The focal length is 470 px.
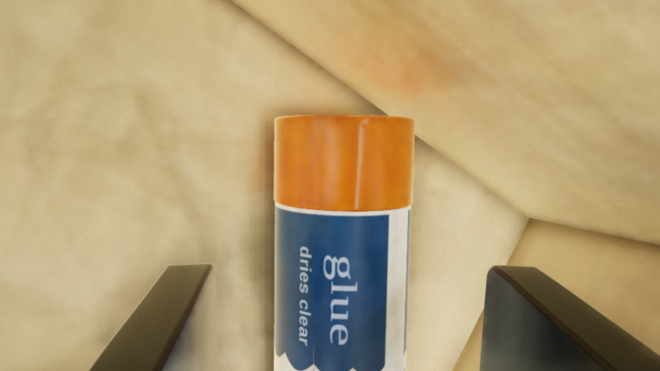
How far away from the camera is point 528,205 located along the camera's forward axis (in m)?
0.12

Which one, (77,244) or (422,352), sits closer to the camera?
(77,244)

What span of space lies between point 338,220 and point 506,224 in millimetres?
68

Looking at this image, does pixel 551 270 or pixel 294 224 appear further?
pixel 551 270

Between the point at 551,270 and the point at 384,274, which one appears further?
the point at 551,270

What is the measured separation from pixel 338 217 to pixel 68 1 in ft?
0.21

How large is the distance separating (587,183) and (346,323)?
0.171 ft

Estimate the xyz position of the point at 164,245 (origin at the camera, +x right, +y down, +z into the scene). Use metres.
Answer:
(-0.034, 0.012, 0.093)

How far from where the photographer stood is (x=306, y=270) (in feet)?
0.27

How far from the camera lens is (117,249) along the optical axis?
0.294 feet

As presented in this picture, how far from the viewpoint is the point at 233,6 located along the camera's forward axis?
3.72 inches

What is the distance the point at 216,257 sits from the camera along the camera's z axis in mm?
98

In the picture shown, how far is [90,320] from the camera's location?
0.291 ft

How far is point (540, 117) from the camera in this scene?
0.249ft

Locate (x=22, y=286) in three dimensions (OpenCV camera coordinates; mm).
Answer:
(-58, 19, 83)

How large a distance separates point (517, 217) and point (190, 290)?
0.323ft

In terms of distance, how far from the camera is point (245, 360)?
0.336 ft

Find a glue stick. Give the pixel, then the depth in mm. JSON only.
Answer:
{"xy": [326, 301], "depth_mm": 81}
